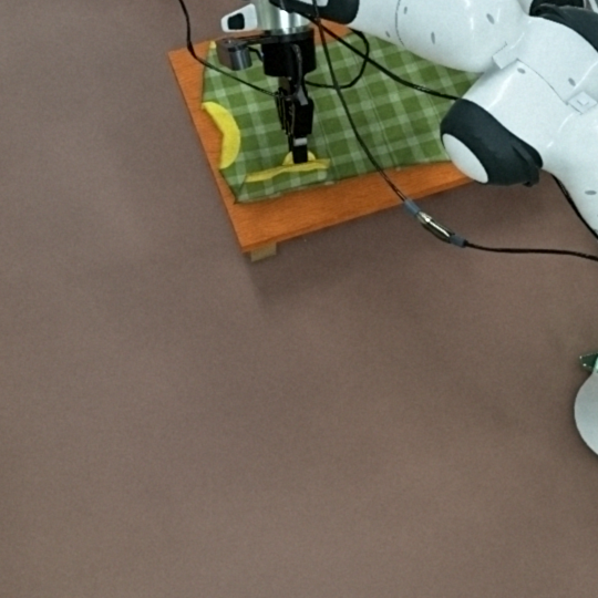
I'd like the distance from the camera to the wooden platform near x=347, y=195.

Roughly 1.65 m.

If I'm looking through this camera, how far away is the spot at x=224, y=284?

Roughly 1.70 m.

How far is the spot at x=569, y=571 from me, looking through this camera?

Roughly 1.53 m.

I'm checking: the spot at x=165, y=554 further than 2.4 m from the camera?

Nope.

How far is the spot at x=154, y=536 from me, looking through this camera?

Roughly 1.54 m.

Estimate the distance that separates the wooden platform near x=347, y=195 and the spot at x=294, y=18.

Roughly 0.28 m.

